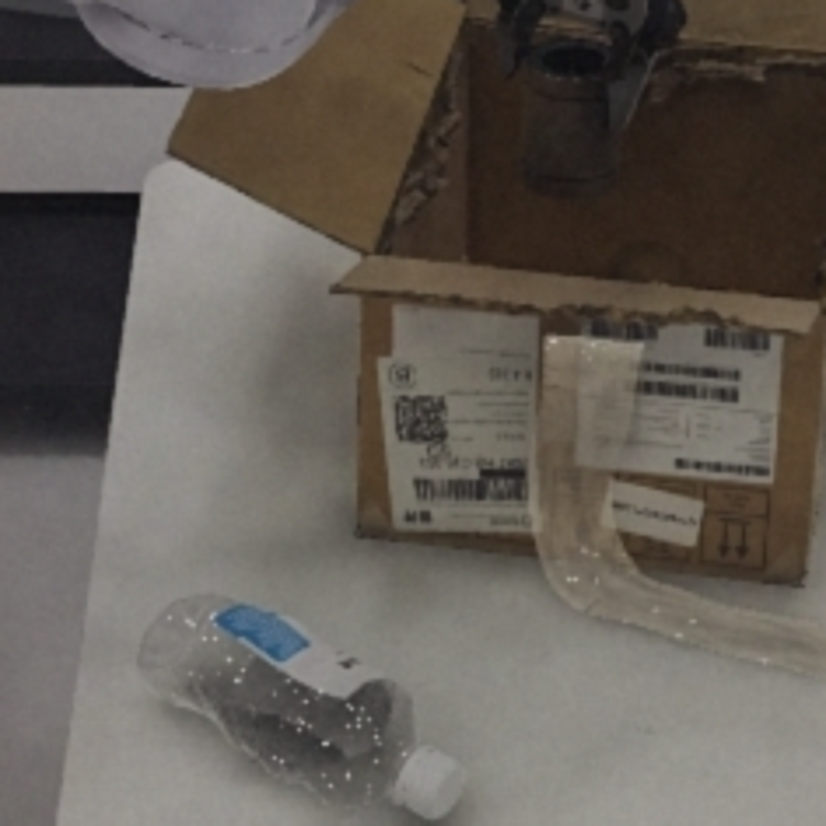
Prompt: how wide would u say the clear plastic bottle near (288, 722) is
I need it in m.
Response: 0.07 metres

Prompt: distance from the clear plastic bottle near (288, 722) to the clear tape strip near (568, 414) (m)?
Response: 0.24 metres

Prompt: If I'm looking through this camera, how far away is the clear plastic bottle near (288, 722) (m)?
Response: 1.92 metres

Prompt: Looking at this photo, what's the depth of the clear tape strip (m)?
Response: 2.06 metres

